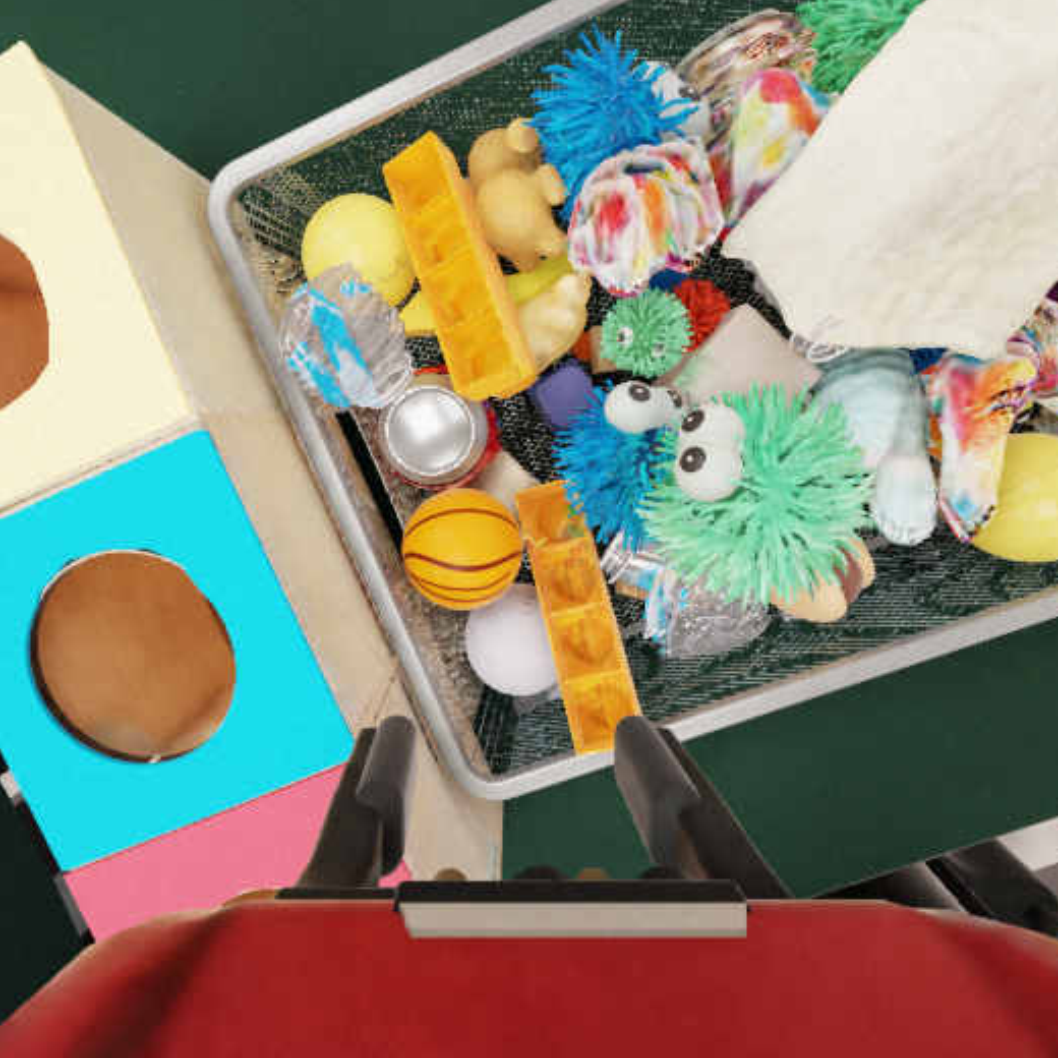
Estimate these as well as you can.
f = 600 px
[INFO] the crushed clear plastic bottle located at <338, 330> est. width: 0.068m
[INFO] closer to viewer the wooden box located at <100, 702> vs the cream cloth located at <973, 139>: the cream cloth
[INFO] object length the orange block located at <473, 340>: 0.131m
